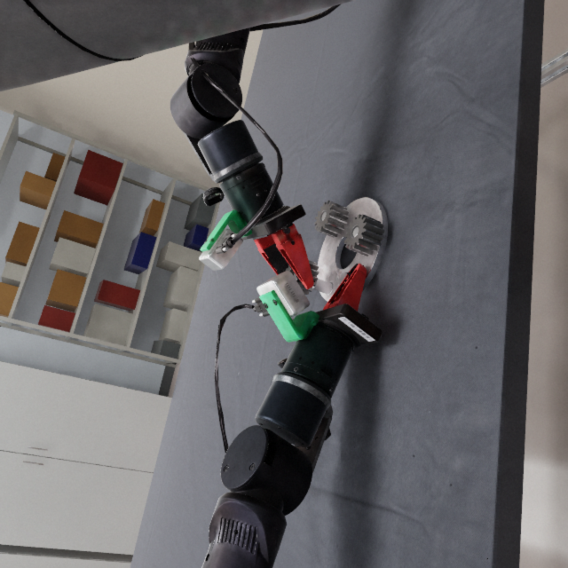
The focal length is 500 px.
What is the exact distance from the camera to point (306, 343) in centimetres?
50.2

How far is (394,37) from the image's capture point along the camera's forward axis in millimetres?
703

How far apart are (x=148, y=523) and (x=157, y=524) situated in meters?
0.062

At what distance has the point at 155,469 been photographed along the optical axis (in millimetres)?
1089

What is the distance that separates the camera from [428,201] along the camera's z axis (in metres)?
0.524

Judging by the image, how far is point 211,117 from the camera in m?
0.551

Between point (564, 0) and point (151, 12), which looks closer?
point (151, 12)

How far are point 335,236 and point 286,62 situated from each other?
0.655 meters

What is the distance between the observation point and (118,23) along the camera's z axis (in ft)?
0.372

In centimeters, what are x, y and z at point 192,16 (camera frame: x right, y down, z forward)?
(-2.1, -6.1, 11.5)

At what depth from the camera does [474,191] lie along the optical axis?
467 mm

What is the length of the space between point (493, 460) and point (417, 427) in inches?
3.28

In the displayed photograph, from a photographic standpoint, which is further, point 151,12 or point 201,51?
point 201,51

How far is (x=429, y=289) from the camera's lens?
1.580 ft

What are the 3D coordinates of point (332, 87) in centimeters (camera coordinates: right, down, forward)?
(8.2, -33.2, 85.1)

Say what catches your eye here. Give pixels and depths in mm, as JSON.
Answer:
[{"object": "silver gear", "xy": [339, 218], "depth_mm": 645}]

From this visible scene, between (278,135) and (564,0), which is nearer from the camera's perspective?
(278,135)

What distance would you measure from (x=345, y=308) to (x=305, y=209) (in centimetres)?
34.5
